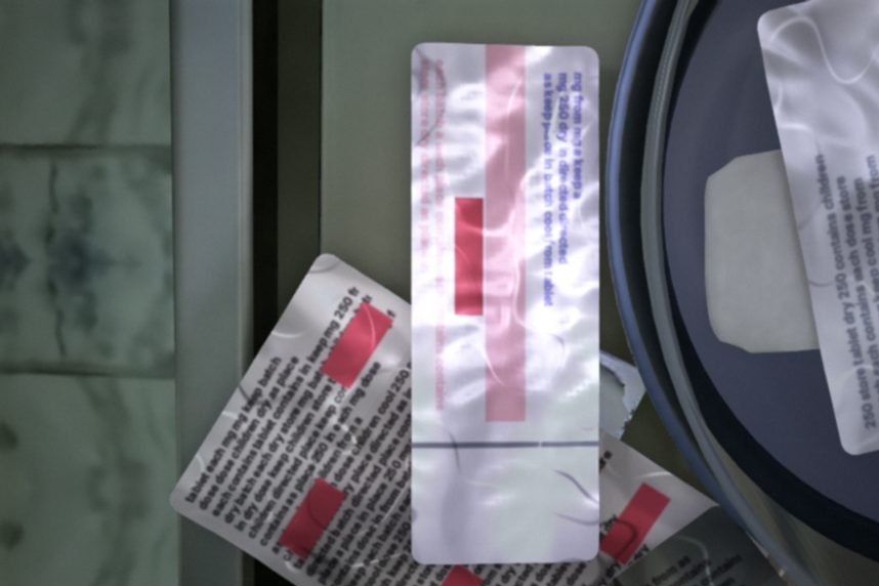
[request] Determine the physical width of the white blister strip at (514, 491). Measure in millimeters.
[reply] 42
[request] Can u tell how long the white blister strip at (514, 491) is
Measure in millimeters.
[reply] 116
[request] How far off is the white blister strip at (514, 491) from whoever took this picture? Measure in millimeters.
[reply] 176
